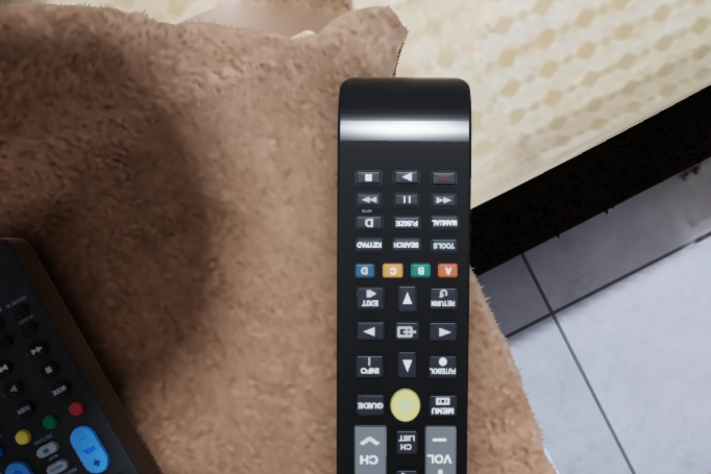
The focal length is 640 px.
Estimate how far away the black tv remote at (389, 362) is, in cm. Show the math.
Actual span ~ 4.6 cm
Edge pixels: (336, 362), (468, 362)
Span in the image = 468 - 336 = 132 px
Distance = focal length * actual span / span in the image = 640 * 4.6 / 132 = 22.3 cm
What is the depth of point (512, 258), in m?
1.01
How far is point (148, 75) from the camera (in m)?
0.24
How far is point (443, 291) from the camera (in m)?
0.22
